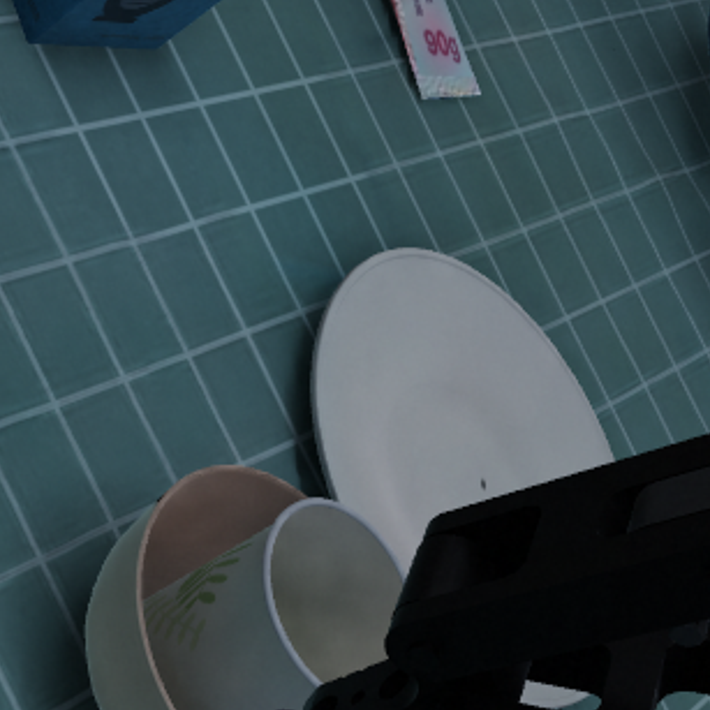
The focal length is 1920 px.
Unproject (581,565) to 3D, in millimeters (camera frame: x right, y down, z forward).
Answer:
(30, 28, 260)

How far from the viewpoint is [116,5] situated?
727 mm

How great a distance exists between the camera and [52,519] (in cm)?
64.0

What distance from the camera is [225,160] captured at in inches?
31.16

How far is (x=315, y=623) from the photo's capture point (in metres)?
0.64

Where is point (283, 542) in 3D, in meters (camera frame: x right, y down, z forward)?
(-0.023, 0.061, 0.626)

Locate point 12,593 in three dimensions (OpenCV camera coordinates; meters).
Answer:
(-0.111, 0.077, 0.614)

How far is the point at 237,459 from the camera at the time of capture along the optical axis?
72.3 cm

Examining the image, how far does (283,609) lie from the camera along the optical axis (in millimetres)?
646

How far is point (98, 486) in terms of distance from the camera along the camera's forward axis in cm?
66.3

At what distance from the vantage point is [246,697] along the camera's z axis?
588mm

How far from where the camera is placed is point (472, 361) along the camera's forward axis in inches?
33.71
